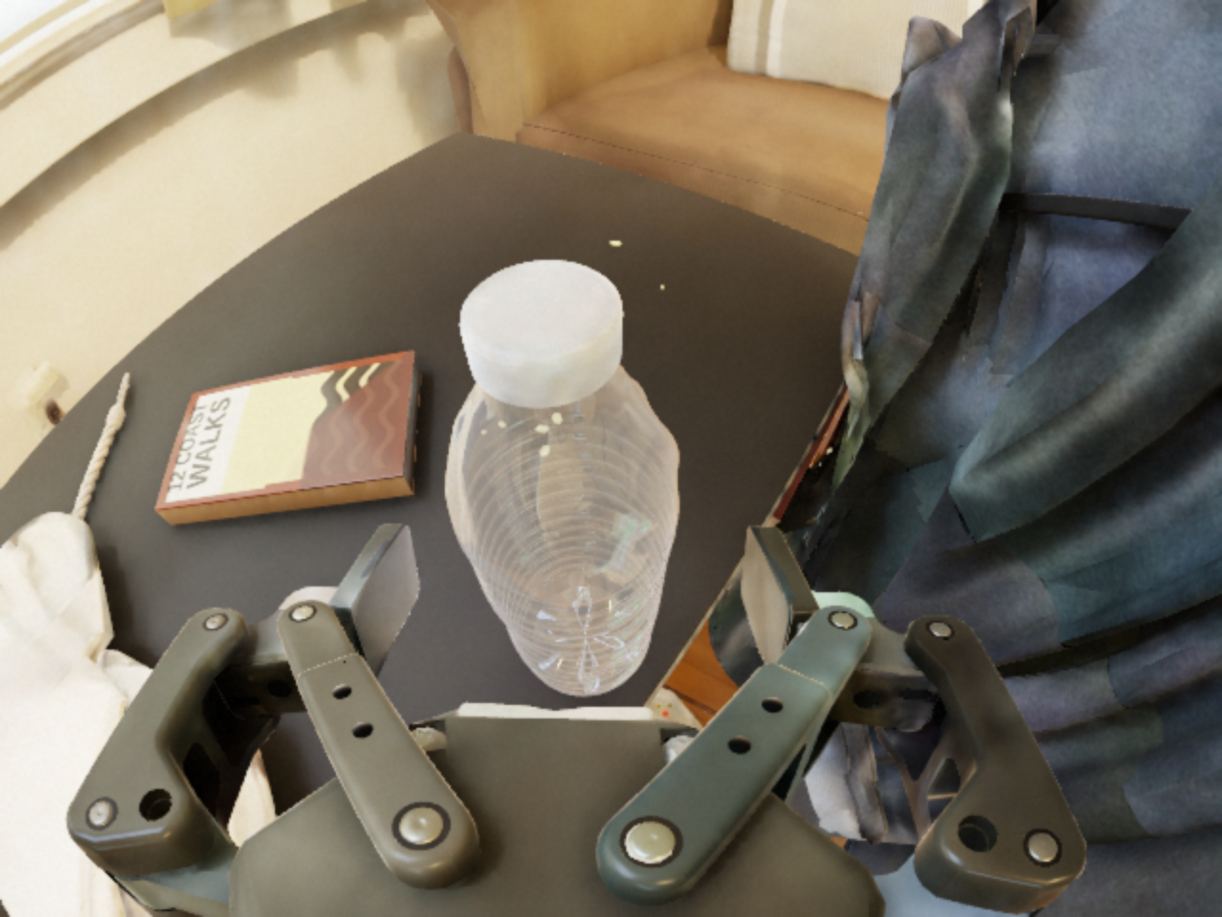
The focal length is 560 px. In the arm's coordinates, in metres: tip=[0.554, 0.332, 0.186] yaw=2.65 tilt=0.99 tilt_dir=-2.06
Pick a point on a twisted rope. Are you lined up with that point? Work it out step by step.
Twisted rope: at (83, 499)
Spot straight below the gripper: (594, 652)
Error right in the picture ≈ -0.398 m
Error up in the picture ≈ 0.072 m
Picture right, in the arm's axes = (cos(yaw), sin(yaw)) = (cos(2.65), sin(2.65)) = (-0.882, 0.472)
Picture up, in the arm's axes = (-sin(yaw), cos(yaw)) = (-0.472, -0.882)
Move = error right * picture right + error up * picture up = -0.398 * (-0.882, 0.472) + 0.072 * (-0.472, -0.882) = (0.317, -0.251) m
Target = tip + move = (0.554, 0.332) + (0.317, -0.251) = (0.871, 0.081) m
Distance to move = sqrt(0.317^2 + (-0.251)^2) = 0.404 m
Lined up (within 0.02 m)? 0.404 >= 0.02, so no
